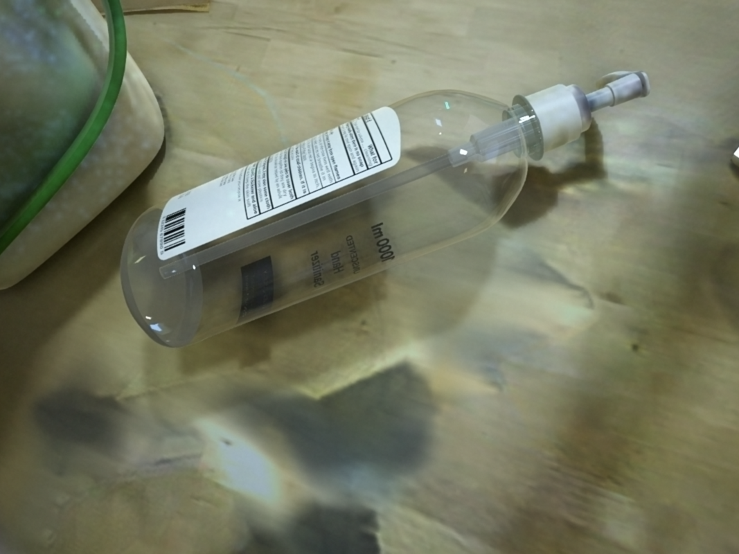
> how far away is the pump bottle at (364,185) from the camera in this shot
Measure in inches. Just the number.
8.9
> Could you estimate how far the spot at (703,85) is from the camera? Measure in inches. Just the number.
11.7
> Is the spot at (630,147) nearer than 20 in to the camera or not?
yes
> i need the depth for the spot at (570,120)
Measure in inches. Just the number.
9.8
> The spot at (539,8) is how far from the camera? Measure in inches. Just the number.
12.8
